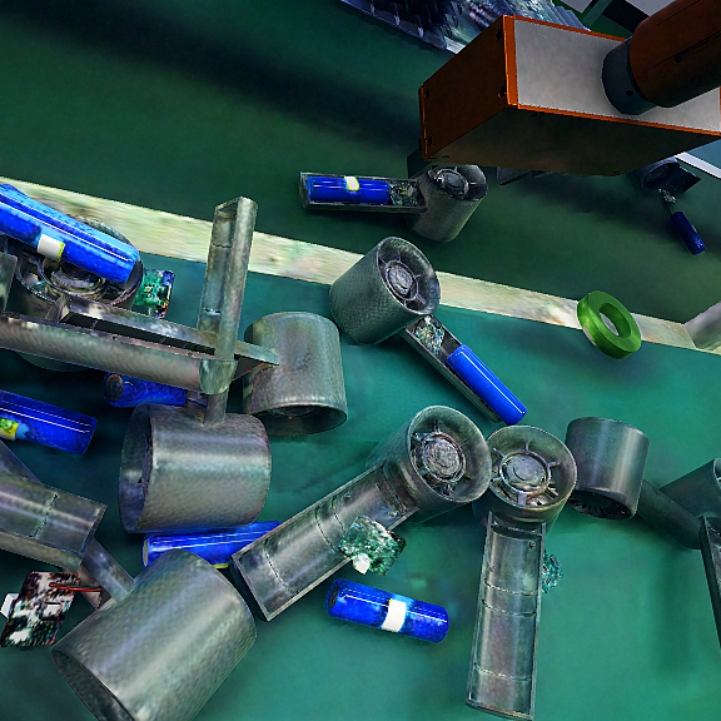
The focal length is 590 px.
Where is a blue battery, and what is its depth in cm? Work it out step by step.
Location: (371, 602)
Endpoints: (326, 595), (449, 627)
Size in pixels = √((449 − 326)² + (627 − 595)²) = 127 px
Real size ≈ 6.5 cm
Distance from the camera = focal length × real size / size in pixels = 590 × 6.5 / 127 = 30.2 cm
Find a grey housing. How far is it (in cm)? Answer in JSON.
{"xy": [276, 572], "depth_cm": 26.6}
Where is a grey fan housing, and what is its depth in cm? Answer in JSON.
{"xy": [396, 274], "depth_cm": 36.4}
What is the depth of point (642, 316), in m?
0.61
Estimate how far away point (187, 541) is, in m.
0.26
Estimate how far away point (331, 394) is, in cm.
29.0
